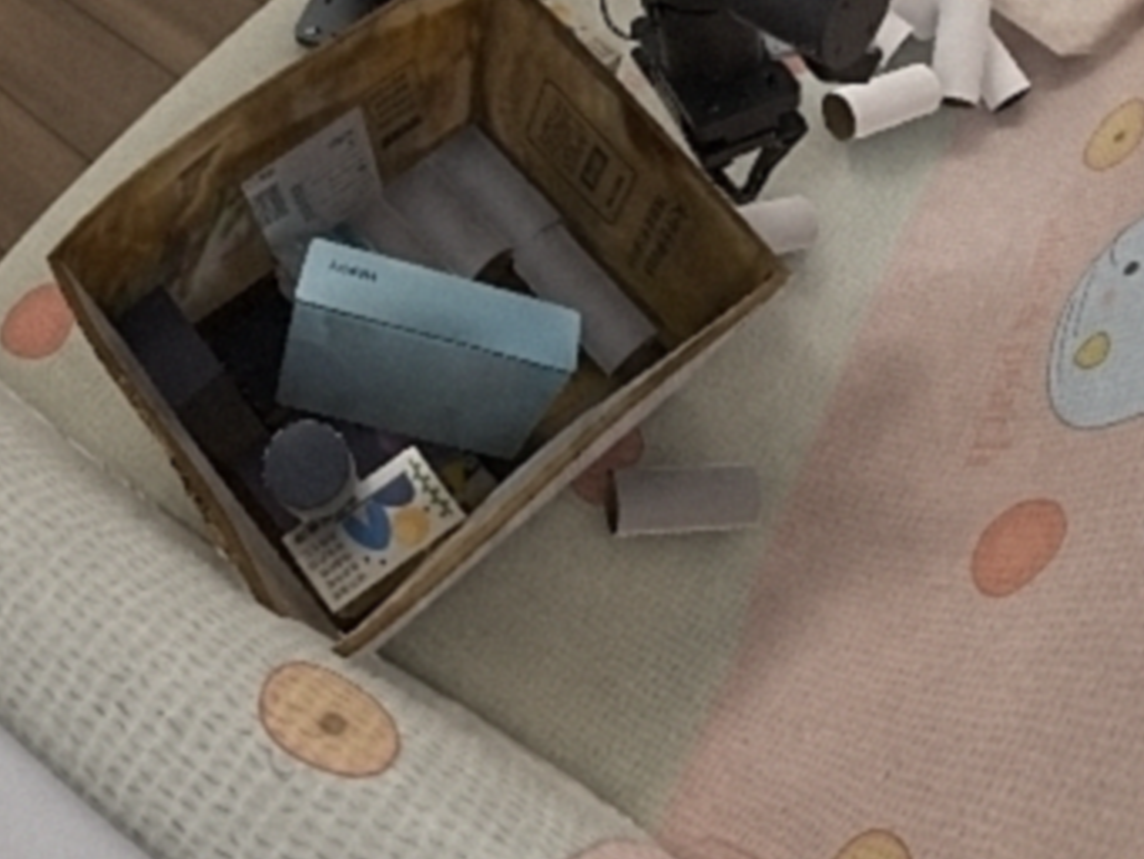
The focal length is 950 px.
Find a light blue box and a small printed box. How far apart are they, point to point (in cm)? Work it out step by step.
Light blue box: at (367, 320), depth ~ 46.4 cm
Small printed box: at (384, 515), depth ~ 46.4 cm
Difference across the image ~ 9.9 cm
Depth difference = 46.4 - 46.4 = 0.0 cm
Total distance = sqrt(difference across the image**2 + depth difference**2) = sqrt(9.9**2 + 0.0**2) = 9.9 cm
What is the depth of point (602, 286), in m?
0.60
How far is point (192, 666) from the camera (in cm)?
30.9
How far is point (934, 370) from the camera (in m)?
0.66
